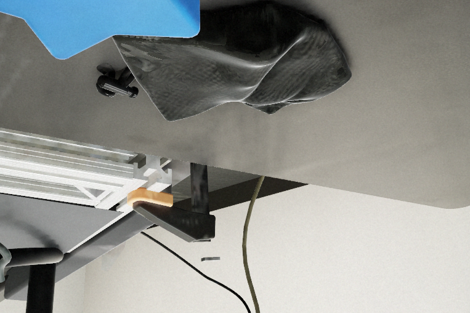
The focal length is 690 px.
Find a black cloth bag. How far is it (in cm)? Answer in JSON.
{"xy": [282, 45], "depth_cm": 35.8}
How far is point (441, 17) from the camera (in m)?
0.390
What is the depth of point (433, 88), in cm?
46.6
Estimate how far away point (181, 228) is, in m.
0.642
